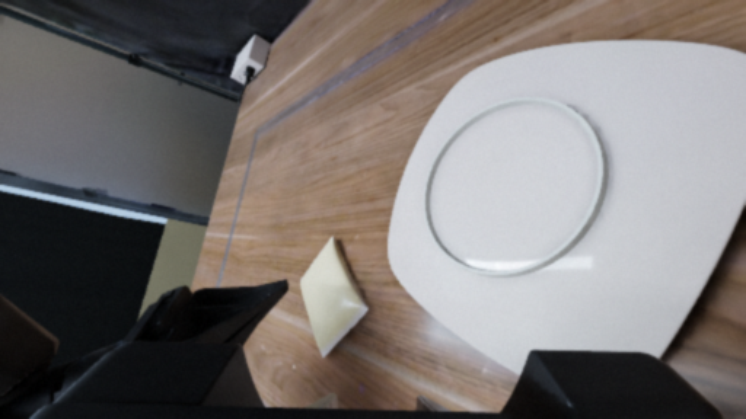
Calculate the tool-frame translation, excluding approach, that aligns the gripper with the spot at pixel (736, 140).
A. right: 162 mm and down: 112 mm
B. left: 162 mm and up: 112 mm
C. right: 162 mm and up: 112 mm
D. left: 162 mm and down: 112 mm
C. right: 162 mm and up: 112 mm
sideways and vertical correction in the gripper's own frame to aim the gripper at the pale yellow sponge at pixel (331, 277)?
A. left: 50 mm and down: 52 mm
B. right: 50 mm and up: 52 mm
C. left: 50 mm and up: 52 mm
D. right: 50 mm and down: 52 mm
A. left: 50 mm and down: 52 mm
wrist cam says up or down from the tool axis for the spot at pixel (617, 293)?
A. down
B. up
B. up
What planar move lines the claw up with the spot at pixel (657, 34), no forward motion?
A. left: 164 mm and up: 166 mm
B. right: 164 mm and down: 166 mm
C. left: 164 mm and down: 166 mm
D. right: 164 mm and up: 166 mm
D. right: 164 mm and up: 166 mm
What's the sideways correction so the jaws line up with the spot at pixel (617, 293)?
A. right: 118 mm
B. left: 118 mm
A. right: 118 mm
